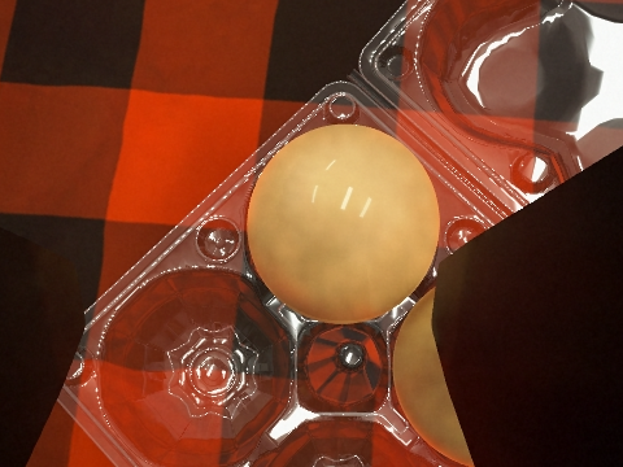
Estimate the distance between the camera and the egg @ [354, 183].
1) 5.5 in
2) 3.7 in
1
In terms of depth, which comes first from the camera: the surface at [143, 88] or the surface at [566, 418]?
1) the surface at [566, 418]
2) the surface at [143, 88]
1
distance camera the surface at [29, 17]
1) 8.8 in
2) 2.4 in
3) 4.6 in
4) 16.9 in
1
Which is nearer in depth, the surface at [438, 413] or the surface at [522, 449]?
1) the surface at [522, 449]
2) the surface at [438, 413]
1
Please report the distance between the lens and the surface at [231, 75].
1) 4.2 in
2) 8.7 in
3) 3.0 in
4) 6.1 in
2
